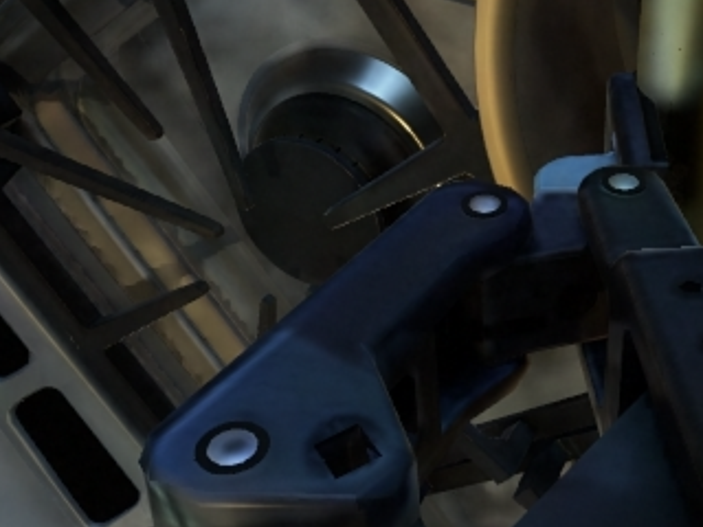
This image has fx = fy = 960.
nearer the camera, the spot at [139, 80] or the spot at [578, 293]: The spot at [578, 293].
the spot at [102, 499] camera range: 52 centimetres.
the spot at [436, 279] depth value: 11 centimetres.
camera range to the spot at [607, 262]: 11 centimetres.
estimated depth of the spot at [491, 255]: 11 centimetres.
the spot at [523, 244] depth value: 12 centimetres.
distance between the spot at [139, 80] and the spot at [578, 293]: 40 centimetres.
